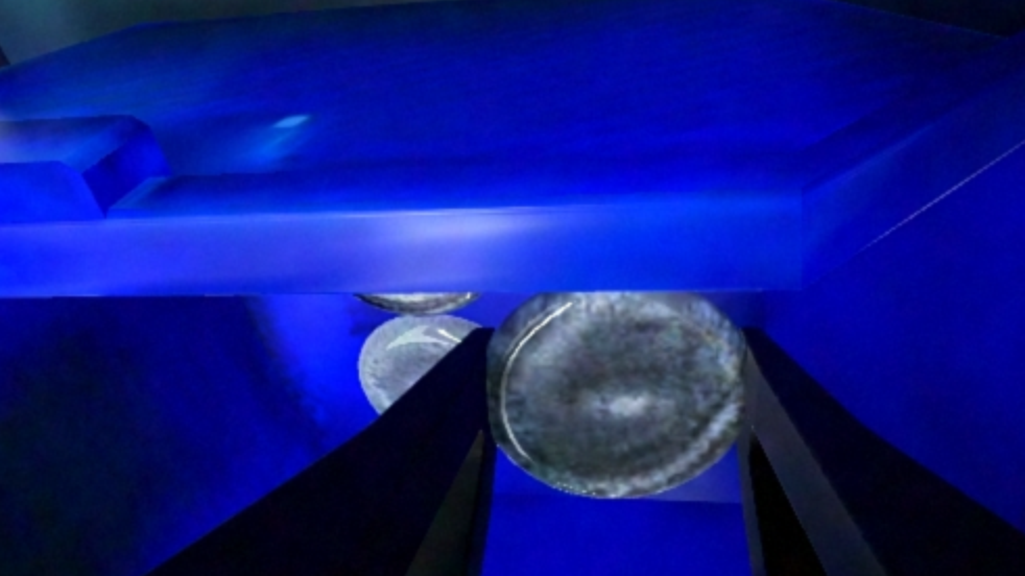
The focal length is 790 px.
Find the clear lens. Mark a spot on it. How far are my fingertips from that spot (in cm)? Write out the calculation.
Where the fingertips would meet: at (617, 360), depth ~ 11.7 cm
Clear lens: at (598, 408), depth ~ 10.7 cm
Ahead = object depth - fingertip depth = 10.7 - 11.7 = -1.0 cm
Right of the fingertips ~ -0.2 cm
Down from the fingertips ~ 0.5 cm
Total distance = sqrt(ahead**2 + right**2 + down**2) = sqrt((-1.0)**2 + (-0.2)**2 + 0.5**2) = 1.1 cm
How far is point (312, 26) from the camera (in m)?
0.120
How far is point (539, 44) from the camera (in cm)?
9.5
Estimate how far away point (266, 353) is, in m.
0.173
